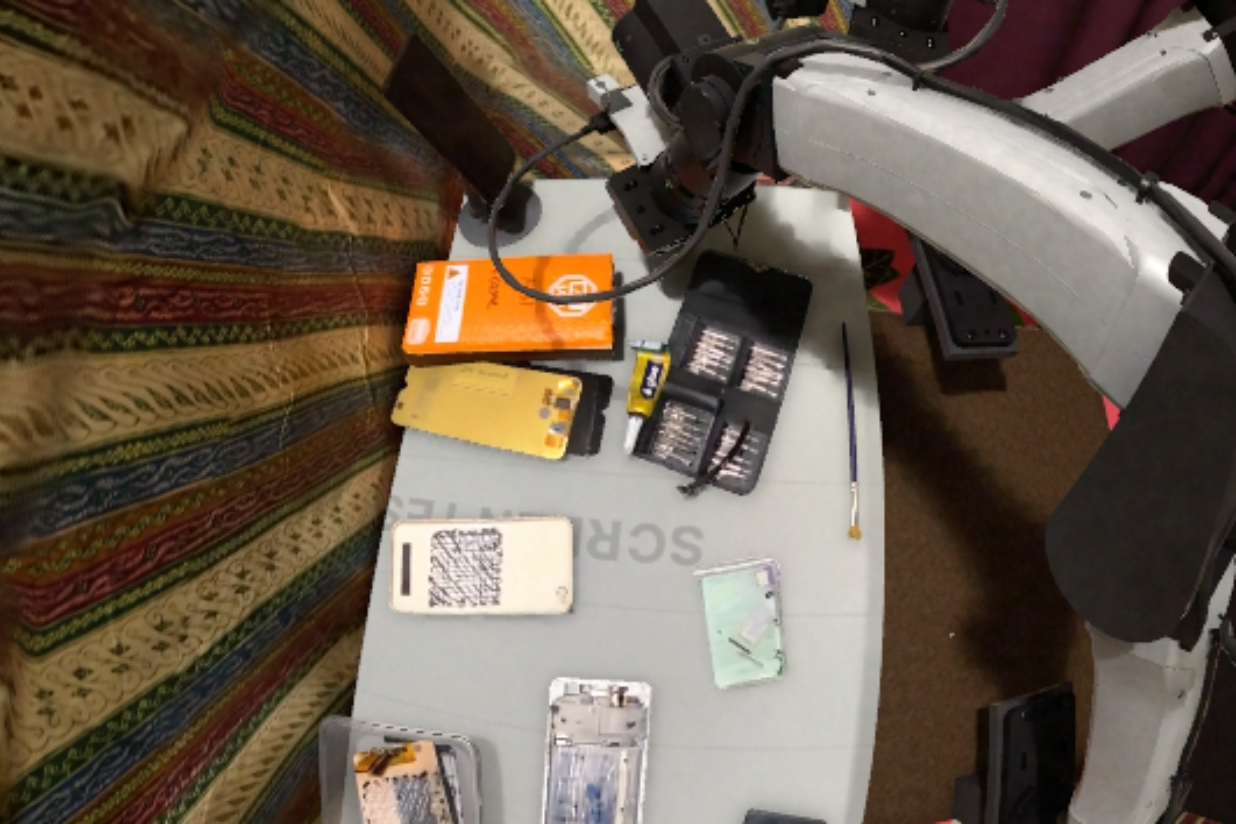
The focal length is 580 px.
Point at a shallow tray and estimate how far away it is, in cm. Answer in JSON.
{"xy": [741, 597], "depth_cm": 35.9}
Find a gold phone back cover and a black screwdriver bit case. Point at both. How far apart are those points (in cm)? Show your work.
Gold phone back cover: at (452, 557), depth ≈ 39.3 cm
Black screwdriver bit case: at (727, 345), depth ≈ 44.3 cm
Difference in the image plane ≈ 25.9 cm
Depth difference = 44.3 - 39.3 = 5.0 cm
Straight-line distance = sqrt(difference in the image plane^2 + depth difference^2) = sqrt(25.9^2 + 5.0^2) = 26.4 cm
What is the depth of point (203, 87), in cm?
22.8
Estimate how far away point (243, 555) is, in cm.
26.1
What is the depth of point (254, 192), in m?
0.282
